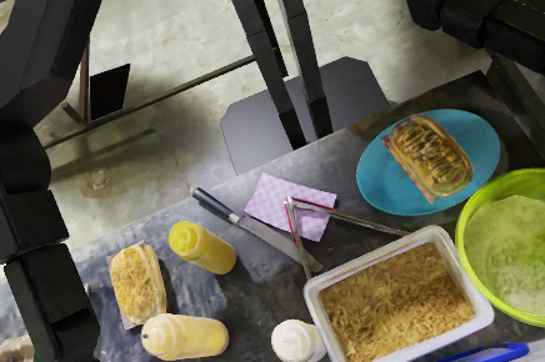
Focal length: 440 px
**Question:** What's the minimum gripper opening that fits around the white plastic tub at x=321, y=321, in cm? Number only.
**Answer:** 17

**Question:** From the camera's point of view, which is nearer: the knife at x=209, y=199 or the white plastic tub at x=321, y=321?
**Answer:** white plastic tub

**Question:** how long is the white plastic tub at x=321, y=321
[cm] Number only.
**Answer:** 26

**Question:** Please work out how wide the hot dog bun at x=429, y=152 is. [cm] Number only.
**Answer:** 11

